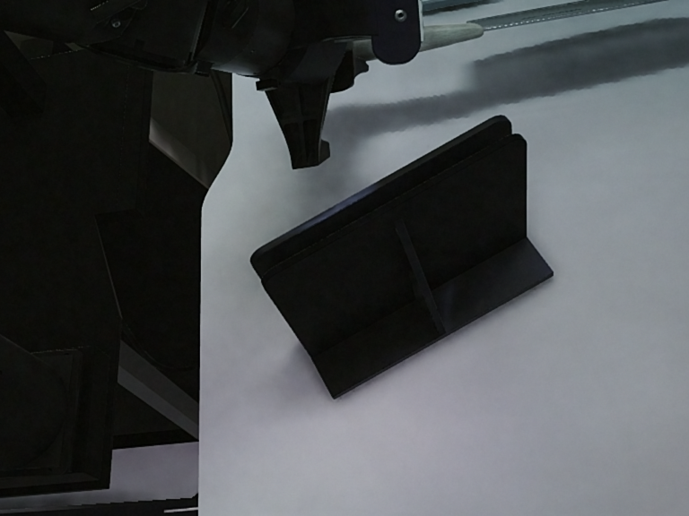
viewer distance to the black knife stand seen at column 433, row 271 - 516 millimeters
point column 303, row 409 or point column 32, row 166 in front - point column 303, row 409
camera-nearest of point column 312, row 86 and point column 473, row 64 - point column 312, row 86
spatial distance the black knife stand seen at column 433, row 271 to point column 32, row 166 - 344 millimeters
